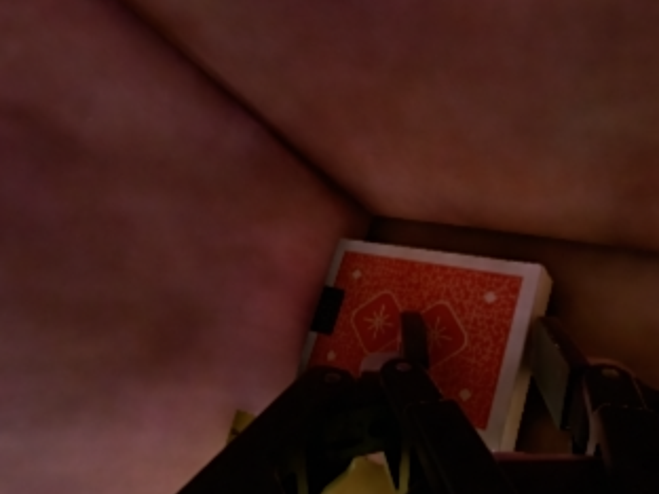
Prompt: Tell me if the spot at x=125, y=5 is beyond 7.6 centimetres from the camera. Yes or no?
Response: Yes.

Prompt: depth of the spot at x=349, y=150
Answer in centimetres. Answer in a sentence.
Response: It's about 17.3 centimetres away.

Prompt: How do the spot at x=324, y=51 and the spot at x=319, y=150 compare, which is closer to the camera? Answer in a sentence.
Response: That's the spot at x=324, y=51.

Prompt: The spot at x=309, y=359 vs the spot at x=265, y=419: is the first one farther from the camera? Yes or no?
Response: Yes.

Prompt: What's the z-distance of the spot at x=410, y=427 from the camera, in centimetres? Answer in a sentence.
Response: That's 9.3 centimetres.

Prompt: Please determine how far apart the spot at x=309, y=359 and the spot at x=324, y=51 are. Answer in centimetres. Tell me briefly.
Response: Around 12.5 centimetres, point to point.

